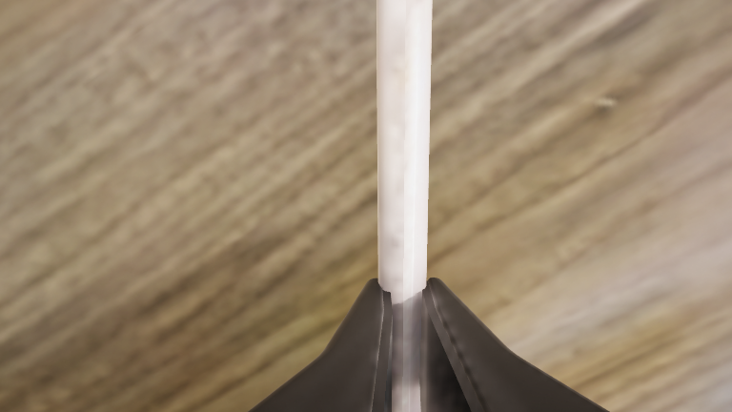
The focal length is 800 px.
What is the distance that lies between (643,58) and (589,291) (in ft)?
0.166

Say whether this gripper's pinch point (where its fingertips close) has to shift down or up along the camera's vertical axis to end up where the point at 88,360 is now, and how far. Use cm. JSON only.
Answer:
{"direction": "down", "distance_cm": 1.9}

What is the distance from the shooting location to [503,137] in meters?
0.154

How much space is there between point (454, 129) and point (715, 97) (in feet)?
0.162

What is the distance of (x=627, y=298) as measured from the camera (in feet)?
0.558

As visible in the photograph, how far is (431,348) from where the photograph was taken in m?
0.090

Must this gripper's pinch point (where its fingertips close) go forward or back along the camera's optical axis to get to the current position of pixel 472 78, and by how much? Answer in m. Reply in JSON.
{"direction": "forward", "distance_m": 0.042}

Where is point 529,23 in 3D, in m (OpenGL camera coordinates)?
(0.030, 0.033, -0.145)

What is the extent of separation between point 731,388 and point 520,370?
12.9cm

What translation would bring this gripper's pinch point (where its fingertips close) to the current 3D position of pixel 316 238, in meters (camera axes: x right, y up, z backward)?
(-0.016, 0.009, -0.057)

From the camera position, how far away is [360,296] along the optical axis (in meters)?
0.097

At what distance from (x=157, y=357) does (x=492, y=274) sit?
0.250 ft

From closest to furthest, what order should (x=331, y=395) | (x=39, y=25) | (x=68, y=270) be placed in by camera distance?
(x=331, y=395)
(x=39, y=25)
(x=68, y=270)

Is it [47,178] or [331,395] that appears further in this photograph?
[47,178]

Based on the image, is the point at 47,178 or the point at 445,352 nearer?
the point at 445,352

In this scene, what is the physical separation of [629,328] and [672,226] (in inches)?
1.00

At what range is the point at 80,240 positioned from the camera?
6.49 inches

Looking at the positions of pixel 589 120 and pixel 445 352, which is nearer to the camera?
pixel 445 352

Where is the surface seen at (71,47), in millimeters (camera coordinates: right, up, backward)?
(-54, 29, -147)

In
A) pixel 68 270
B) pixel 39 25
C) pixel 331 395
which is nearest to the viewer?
pixel 331 395

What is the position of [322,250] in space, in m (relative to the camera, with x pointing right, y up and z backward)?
(-0.009, -0.009, -0.165)

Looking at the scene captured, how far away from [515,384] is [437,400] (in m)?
0.016

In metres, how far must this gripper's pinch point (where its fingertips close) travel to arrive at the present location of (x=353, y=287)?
0.062

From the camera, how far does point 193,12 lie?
0.144 meters

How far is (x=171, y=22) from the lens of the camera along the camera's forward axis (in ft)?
0.476

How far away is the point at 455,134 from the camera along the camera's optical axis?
0.154m

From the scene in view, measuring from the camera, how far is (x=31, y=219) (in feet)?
0.534
